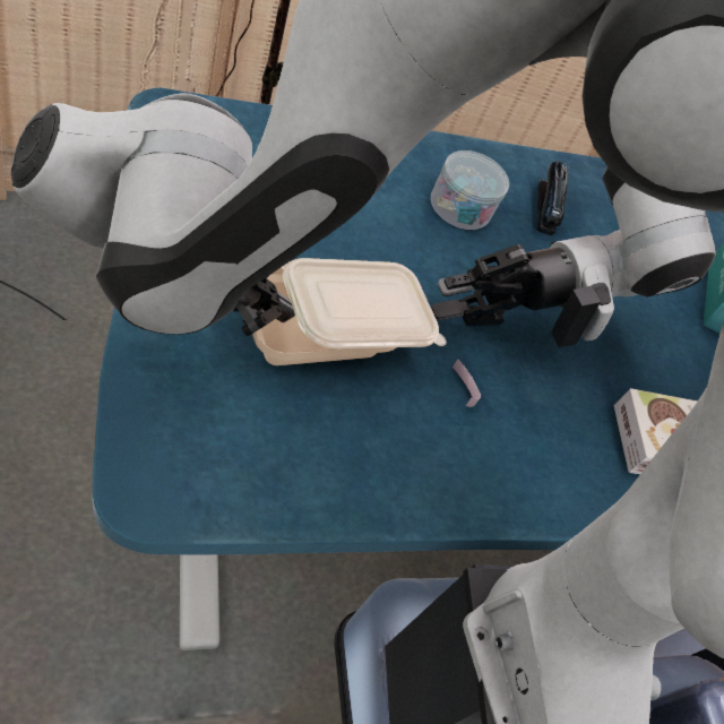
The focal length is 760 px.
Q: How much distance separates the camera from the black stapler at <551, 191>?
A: 45.9 inches
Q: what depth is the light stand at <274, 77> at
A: 54.0 inches
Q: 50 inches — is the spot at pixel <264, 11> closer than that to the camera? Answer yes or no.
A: No
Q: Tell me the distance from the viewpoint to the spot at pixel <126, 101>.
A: 66.3 inches
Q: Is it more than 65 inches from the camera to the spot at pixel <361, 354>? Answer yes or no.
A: No
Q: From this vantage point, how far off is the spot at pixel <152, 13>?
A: 60.2 inches
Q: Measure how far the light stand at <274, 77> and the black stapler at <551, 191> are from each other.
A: 21.8 inches
